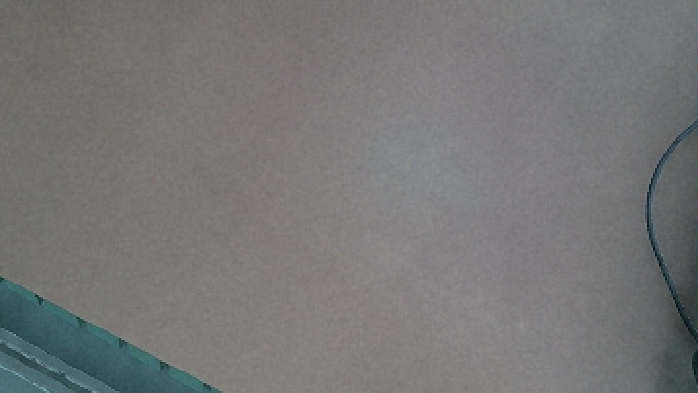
[request] Find the depth of pixel 571,284. In millimeters, please.
[reply] 935 mm
[request] Is the gap between the camera and pixel 675,288 smaller than 2000 mm?
[reply] yes
[request] What's the camera depth reading for pixel 454,4? In millimeters, please.
[reply] 1055 mm
[request] how far is pixel 571,284 from pixel 454,4 in real life
In millimeters, please.
[reply] 311 mm
[request] If you measured from the camera, would pixel 59,69 or pixel 43,362 be closer?
[reply] pixel 59,69
[request] Depth to pixel 325,298, please. In millimeters, please.
[reply] 902 mm
[request] Using depth, how far is pixel 675,288 from pixel 43,362? In millimeters, please.
[reply] 854 mm
[request] Distance of pixel 18,2 from the lens? In millimeters, please.
[reply] 994 mm
